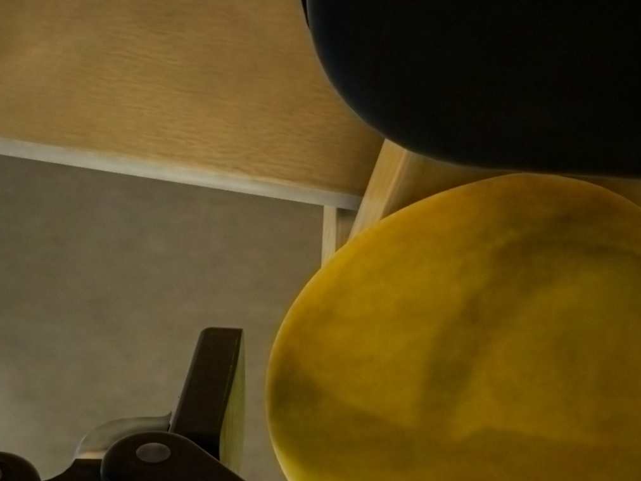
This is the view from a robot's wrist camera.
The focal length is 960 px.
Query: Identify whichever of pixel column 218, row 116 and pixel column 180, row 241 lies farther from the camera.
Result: pixel column 180, row 241
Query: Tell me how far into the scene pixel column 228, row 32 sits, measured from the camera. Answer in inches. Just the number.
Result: 7
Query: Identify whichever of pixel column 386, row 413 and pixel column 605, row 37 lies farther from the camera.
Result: pixel column 386, row 413
